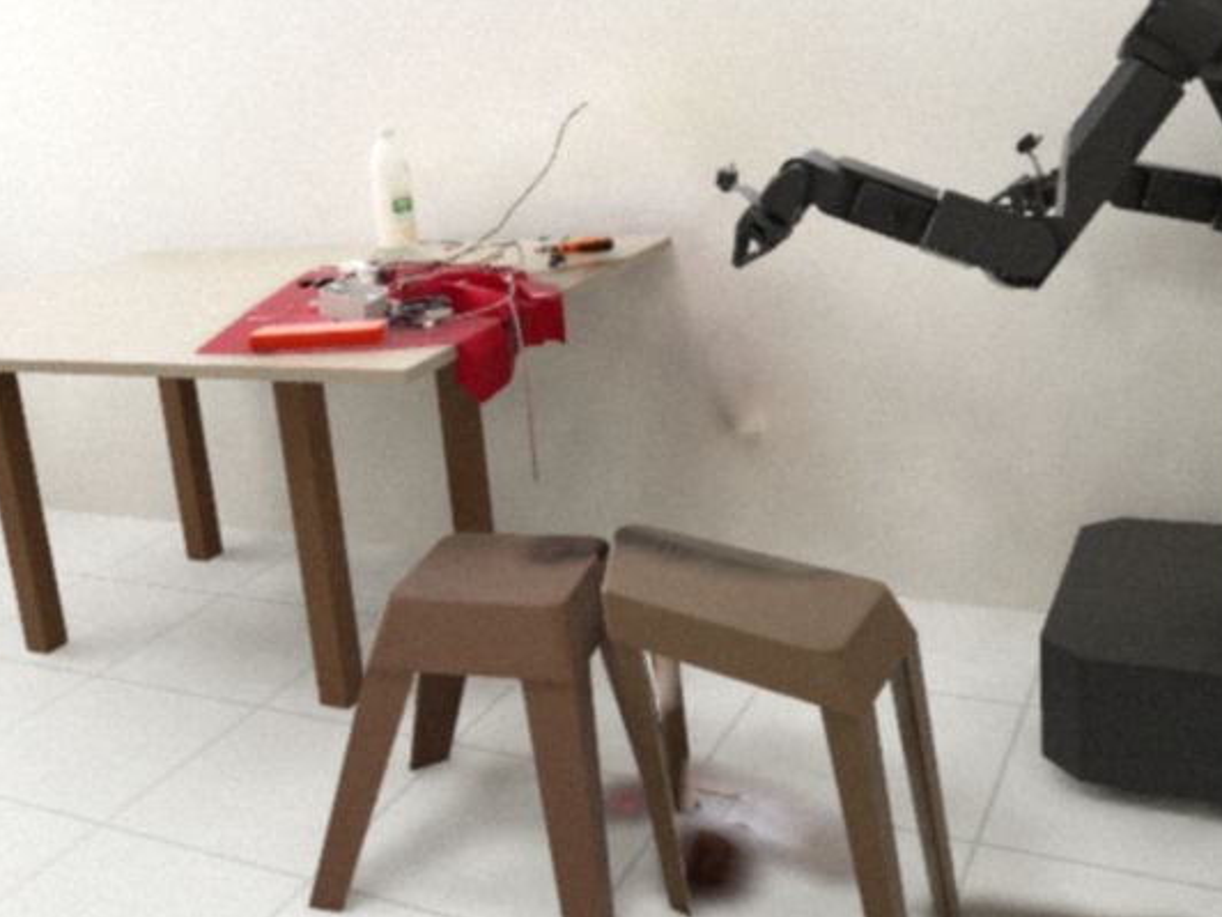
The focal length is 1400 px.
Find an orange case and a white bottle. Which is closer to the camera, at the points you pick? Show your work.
Orange case: at (347, 336), depth: about 227.1 cm
White bottle: at (389, 166), depth: about 309.7 cm
Comparison: 227.1 < 309.7
Closer: orange case
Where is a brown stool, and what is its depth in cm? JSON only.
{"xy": [534, 628], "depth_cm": 203.2}
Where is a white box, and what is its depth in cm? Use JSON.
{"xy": [354, 302], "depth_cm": 238.9}
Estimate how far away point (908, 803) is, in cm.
220.2
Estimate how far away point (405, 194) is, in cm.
312.2
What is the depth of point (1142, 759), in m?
2.087
